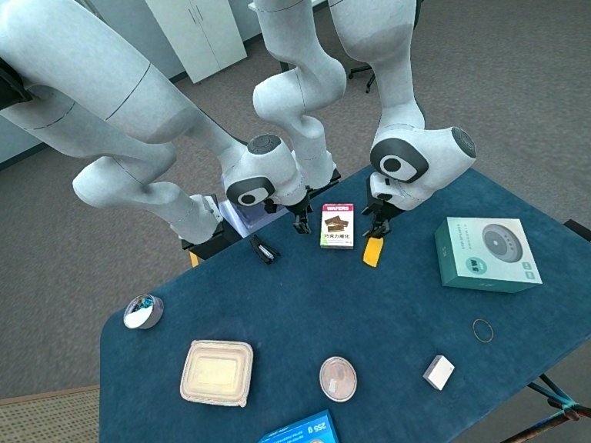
Is the small white box near (442, 371) nearer to the camera than the short round jar near (155, 318), or the other way round?
=> small white box
Where along the depth axis is the dark brown stand near (560, 417), counting from the camera (mm)?
=> 429
Work out which of the spot at pixel (31, 108) and the spot at pixel (442, 278) is closer to the camera.
=> spot at pixel (31, 108)
For this image, determine the depth of the spot at pixel (420, 262). (in mm)
=> 625
How far off is the spot at pixel (520, 288) from whoever took this picture (mm)?
=> 508
When you look at this photo, can you tell me which of the two, the spot at pixel (312, 26) or the spot at pixel (570, 249), is positioned farther away from the camera that took it?
=> spot at pixel (570, 249)
